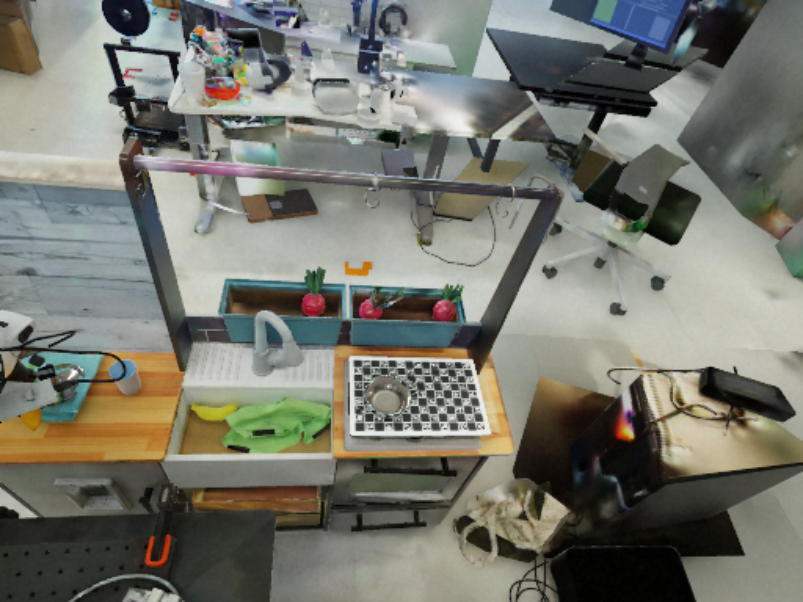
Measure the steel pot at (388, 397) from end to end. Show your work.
Real span: about 10.0 cm
Opposite edges: (364, 390), (409, 402)
Apparent span = sqrt((409 - 364)^2 + (402 - 390)^2) = 47 px
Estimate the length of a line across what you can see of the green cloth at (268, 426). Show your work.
Real span: about 24.3 cm
Opposite edges: (221, 438), (330, 412)
Apparent span = sqrt((330 - 221)^2 + (438 - 412)^2) = 112 px
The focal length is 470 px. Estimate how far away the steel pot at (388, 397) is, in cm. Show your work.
Depth = focal length * real span / apparent span = 470 * 10.0 / 47 = 100.0 cm
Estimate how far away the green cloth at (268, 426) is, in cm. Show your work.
Depth = focal length * real span / apparent span = 470 * 24.3 / 112 = 102.0 cm
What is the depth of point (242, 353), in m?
1.082
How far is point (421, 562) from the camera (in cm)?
137.2
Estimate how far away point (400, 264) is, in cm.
220.6
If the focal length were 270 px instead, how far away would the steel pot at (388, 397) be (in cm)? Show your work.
Depth = focal length * real span / apparent span = 270 * 10.0 / 47 = 57.4 cm
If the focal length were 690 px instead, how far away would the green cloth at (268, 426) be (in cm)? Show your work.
Depth = focal length * real span / apparent span = 690 * 24.3 / 112 = 149.7 cm
